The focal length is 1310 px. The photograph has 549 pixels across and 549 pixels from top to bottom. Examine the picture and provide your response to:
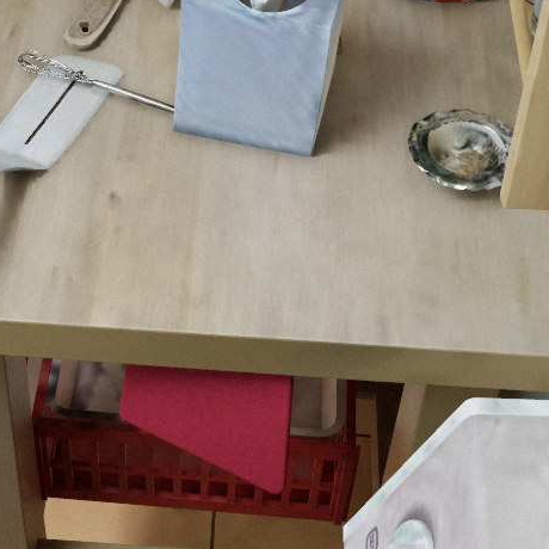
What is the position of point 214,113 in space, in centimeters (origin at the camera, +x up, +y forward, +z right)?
(12.7, 103.7, -4.8)

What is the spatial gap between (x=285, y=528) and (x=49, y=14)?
96.2 cm

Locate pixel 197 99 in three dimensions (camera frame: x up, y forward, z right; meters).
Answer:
(0.138, 1.029, -0.061)

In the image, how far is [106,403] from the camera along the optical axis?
1.41 m

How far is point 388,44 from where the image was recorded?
1.15 meters

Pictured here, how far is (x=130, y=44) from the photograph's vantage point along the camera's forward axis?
112.6cm

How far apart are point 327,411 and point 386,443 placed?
15.1cm

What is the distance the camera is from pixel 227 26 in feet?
3.19

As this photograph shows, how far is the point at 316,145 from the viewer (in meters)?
1.06

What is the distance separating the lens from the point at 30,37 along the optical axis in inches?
44.26

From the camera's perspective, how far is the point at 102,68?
1100 mm

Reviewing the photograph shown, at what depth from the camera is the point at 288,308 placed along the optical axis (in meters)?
0.95

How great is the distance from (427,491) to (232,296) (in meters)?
0.35

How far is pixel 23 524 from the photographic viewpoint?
1321 millimetres

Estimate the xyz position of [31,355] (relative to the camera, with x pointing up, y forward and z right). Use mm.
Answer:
(-59, 960, -178)
